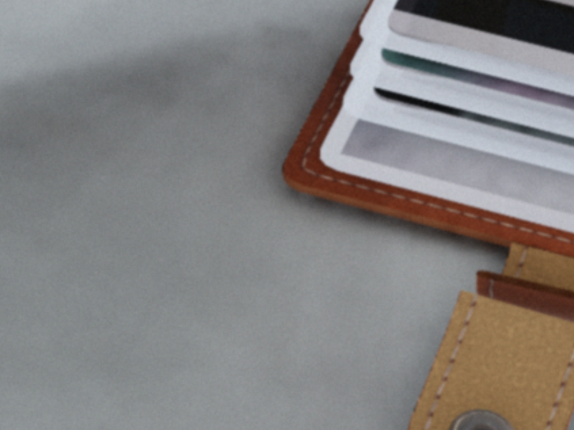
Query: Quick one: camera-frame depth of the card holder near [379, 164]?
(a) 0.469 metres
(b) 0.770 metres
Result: a
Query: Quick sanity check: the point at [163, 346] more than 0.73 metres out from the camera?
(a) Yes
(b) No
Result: b
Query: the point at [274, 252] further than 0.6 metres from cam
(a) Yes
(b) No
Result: b
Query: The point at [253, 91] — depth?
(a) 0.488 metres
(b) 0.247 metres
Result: a
